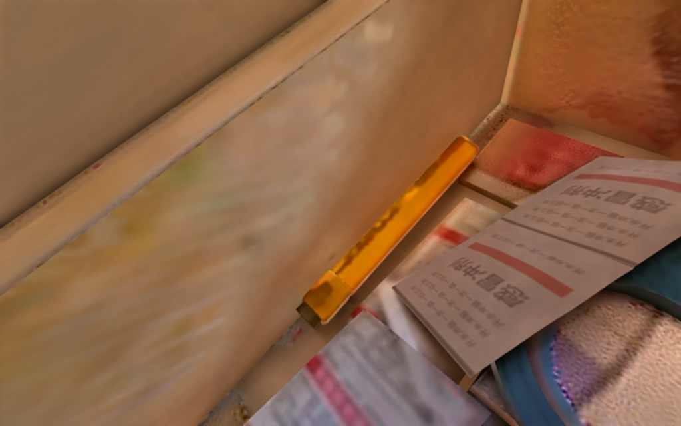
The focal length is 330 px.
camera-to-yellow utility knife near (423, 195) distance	7 inches
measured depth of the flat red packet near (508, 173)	7 inches
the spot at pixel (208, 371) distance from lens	5 inches
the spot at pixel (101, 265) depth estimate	3 inches
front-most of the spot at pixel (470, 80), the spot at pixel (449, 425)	The spot at pixel (449, 425)
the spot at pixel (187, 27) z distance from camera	4 inches
